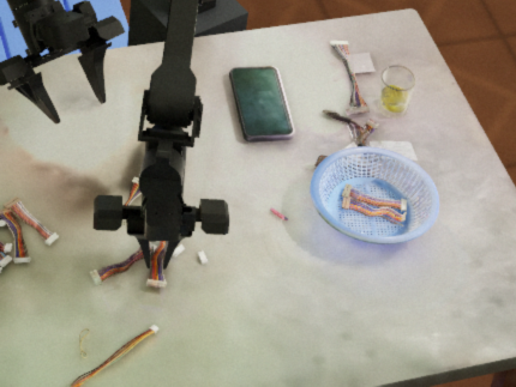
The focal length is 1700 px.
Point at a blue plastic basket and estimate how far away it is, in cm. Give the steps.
Position in the image: (407, 230)
Edges: (311, 179), (439, 211)
Span in pixels = sqrt((439 - 311)^2 + (211 - 179)^2) = 132 px
Physical span ≈ 19.3 cm
Depth = focal length * physical span / span in pixels = 1700 * 19.3 / 132 = 248.6 cm
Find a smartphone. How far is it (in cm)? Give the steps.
Position in the image: (261, 122)
Edges: (236, 110), (285, 97)
Span in pixels = sqrt((285 - 236)^2 + (110 - 97)^2) = 51 px
Physical span ≈ 8.4 cm
Depth = focal length * physical span / span in pixels = 1700 * 8.4 / 51 = 280.0 cm
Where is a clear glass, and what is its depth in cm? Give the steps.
Position in the image: (397, 94)
Edges: (394, 118), (399, 65)
Span in pixels = sqrt((399 - 394)^2 + (118 - 65)^2) = 53 px
Physical span ≈ 8.3 cm
Depth = focal length * physical span / span in pixels = 1700 * 8.3 / 53 = 266.2 cm
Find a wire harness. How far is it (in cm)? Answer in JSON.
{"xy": [151, 283], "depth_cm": 237.2}
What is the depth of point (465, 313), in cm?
241.9
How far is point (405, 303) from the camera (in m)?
2.418
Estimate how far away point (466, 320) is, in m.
2.410
